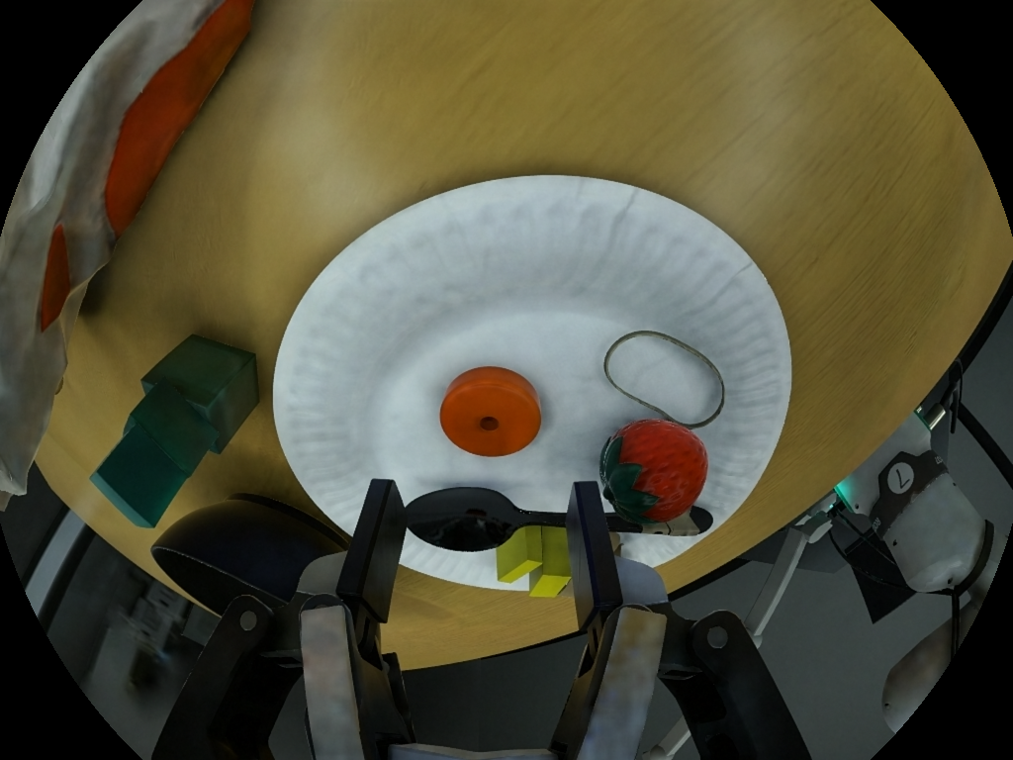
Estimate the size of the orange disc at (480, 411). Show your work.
Actual size ≈ 3.5 cm
Edges: (440, 411), (541, 411)
Size in pixels = 541 − 440 = 101 px
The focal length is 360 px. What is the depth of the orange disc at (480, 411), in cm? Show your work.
Distance from the camera = focal length × actual size / size in pixels = 360 × 3.5 / 101 = 12.5 cm
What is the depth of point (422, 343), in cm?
12.4
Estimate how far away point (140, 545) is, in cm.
32.1
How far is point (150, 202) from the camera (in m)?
0.085
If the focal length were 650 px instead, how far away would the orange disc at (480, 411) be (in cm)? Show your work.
Distance from the camera = focal length × actual size / size in pixels = 650 × 3.5 / 101 = 22.5 cm
